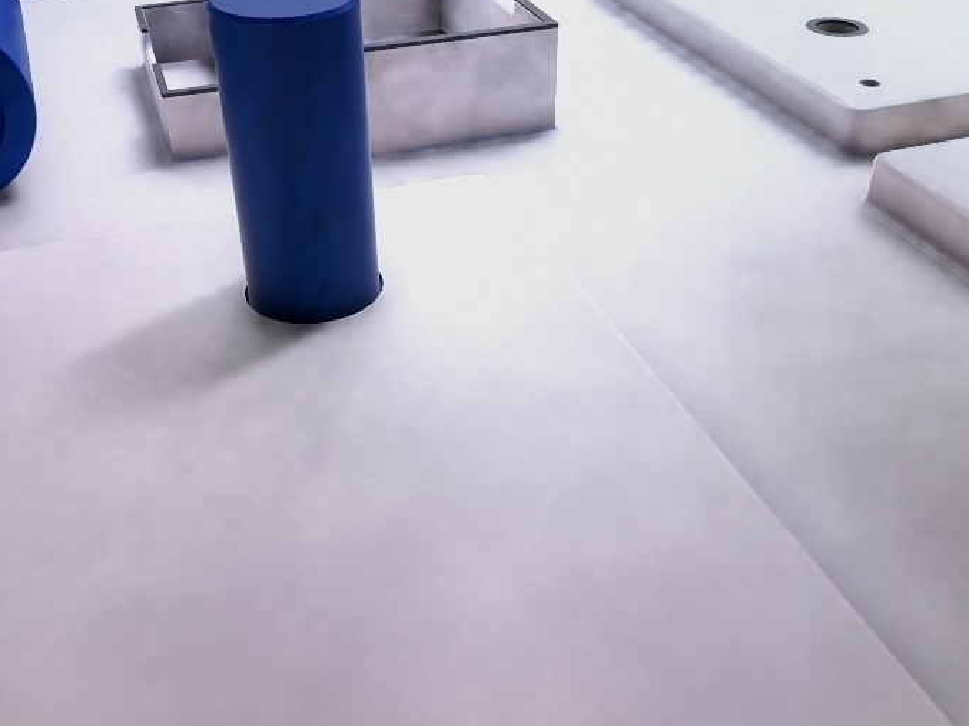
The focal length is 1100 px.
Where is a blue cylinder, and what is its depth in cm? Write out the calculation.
Location: (294, 85)
Opposite edges: (227, 154), (370, 144)
Size in pixels = √((370 - 227)² + (154 - 144)²) = 143 px
True size ≈ 1.6 cm
Depth = focal length · true size / size in pixels = 1100 · 1.6 / 143 = 12.3 cm
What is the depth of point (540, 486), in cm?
10.5
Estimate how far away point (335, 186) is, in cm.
12.2
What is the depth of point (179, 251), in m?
0.144
